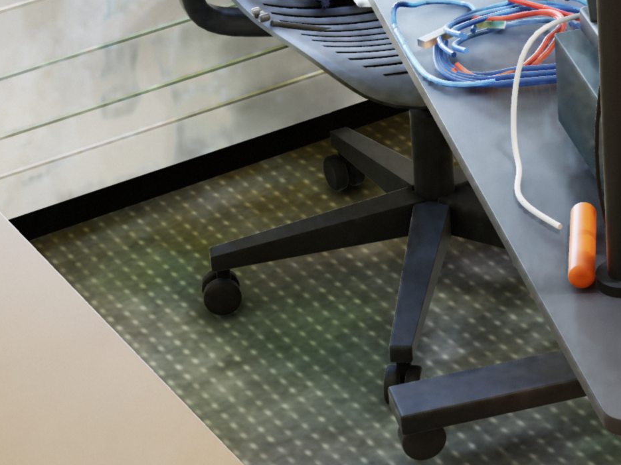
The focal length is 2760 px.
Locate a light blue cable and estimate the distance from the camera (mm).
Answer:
(432,78), 2598 mm

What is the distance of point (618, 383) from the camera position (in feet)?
7.068

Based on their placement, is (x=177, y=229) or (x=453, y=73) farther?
(x=177, y=229)

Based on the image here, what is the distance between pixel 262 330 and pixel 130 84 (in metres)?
0.371

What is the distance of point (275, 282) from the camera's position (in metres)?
3.614

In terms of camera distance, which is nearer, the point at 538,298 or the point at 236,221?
the point at 538,298

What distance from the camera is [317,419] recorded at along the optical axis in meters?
3.335

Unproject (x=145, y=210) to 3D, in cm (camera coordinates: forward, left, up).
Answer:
(380.4, 22.8, 3.0)

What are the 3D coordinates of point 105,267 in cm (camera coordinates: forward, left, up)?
(368.3, 27.3, -4.7)

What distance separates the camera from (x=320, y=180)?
12.577 feet

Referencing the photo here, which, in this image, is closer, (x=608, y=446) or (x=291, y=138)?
(x=608, y=446)

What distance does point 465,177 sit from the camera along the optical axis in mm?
3538

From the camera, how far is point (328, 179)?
380.5 cm

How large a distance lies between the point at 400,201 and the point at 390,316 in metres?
0.148

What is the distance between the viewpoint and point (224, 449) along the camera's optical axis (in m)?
1.978

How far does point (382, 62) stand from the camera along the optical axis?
3206 millimetres

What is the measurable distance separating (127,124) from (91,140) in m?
0.053

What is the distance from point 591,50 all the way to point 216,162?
1.493 meters
